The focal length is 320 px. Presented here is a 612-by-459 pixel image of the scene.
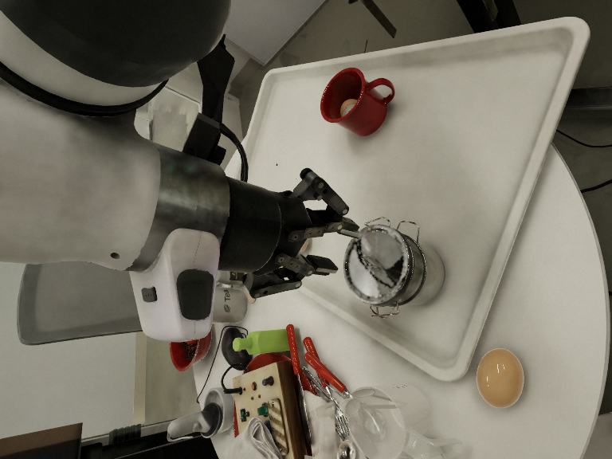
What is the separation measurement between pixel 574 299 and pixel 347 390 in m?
0.334

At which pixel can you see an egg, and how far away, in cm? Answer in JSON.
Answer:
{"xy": [496, 391], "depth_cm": 34.2}

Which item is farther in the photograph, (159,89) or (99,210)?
(159,89)

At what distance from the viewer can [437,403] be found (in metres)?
0.421

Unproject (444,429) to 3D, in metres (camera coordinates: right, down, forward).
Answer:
(0.176, 0.254, 0.411)

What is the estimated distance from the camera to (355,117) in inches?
20.48

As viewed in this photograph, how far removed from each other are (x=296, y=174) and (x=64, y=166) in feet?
1.843

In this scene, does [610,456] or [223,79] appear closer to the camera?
[223,79]

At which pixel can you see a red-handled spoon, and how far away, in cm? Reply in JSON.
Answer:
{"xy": [330, 378], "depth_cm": 53.0}

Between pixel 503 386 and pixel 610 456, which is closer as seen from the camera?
pixel 503 386

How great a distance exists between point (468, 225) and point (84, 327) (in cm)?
109.1

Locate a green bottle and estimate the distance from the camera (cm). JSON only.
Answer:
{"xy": [277, 339], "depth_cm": 59.3}

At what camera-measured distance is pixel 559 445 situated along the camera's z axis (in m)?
0.332

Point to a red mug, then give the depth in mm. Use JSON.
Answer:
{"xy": [368, 123], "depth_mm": 541}

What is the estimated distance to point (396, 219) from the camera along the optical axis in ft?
1.662

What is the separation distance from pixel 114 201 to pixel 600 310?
0.441m

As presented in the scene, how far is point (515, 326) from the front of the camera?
0.377 metres

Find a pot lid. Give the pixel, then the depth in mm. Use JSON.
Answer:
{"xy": [373, 276], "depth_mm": 406}

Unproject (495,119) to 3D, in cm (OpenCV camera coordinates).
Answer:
(25.1, -14.5, 42.8)

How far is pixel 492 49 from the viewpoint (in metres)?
0.438

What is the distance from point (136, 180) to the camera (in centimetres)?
17.8

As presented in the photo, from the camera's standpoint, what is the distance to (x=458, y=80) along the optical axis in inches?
18.68
